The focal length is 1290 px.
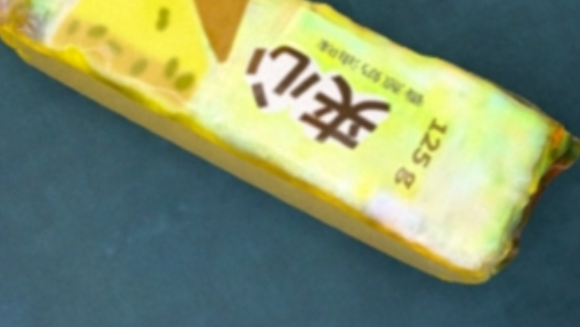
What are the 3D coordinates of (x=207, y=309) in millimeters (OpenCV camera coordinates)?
(-29, 52, 455)

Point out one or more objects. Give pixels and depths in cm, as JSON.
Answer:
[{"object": "yellow biscuit pack", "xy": [264, 65], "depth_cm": 41.6}]

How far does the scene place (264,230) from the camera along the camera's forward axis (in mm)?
462

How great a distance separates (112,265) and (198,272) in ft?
0.101

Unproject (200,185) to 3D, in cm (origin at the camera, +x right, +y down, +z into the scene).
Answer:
(-3.2, 0.8, 46.3)

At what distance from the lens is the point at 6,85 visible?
464 mm

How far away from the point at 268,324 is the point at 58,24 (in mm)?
128

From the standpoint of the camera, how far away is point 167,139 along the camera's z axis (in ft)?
1.499

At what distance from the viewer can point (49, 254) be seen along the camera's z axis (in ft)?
1.492

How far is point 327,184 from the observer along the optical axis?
0.415 metres

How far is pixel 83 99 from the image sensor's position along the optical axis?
0.466 m

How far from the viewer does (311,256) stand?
1.513 ft

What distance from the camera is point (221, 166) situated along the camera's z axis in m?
0.453

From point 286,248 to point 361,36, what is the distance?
0.279 ft
